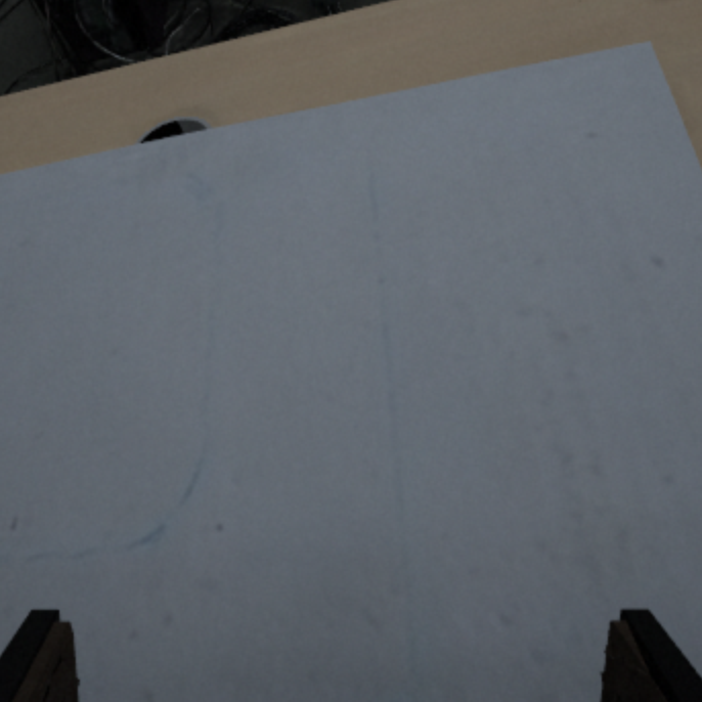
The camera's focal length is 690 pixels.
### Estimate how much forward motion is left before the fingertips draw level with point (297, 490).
13.0cm

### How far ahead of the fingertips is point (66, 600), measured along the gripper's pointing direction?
12.3cm

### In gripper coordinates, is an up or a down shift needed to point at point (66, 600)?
down

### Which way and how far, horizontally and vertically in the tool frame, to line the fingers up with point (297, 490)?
1.0cm left, 4.1cm down

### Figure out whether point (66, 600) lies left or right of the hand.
left

